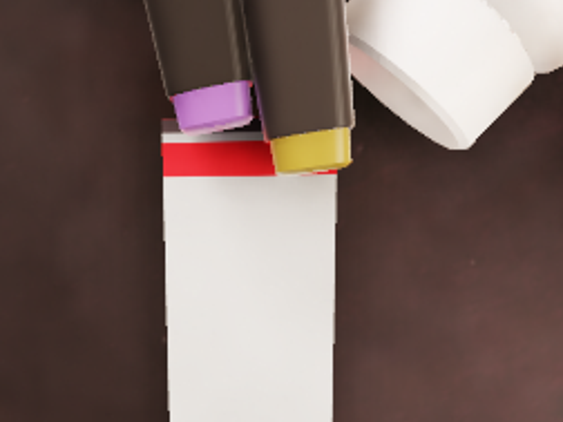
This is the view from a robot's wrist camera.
Query: At what distance from the camera does the black marker at pixel (284, 45) appear? Measure in cm. Just the number.
Result: 10.5
Query: Depth reading at the surface at (193, 403)? Measure in cm. Just the number.
Result: 12.0
Query: depth from camera for the surface at (208, 396)
Measure in cm. Just the number.
Result: 12.0
Query: Checking: how far is the surface at (208, 369) from my camera right now? Measure in cm. Just the number.
Result: 12.0
Query: distance camera the surface at (360, 45)
Measure in cm. Just the number.
Result: 11.4
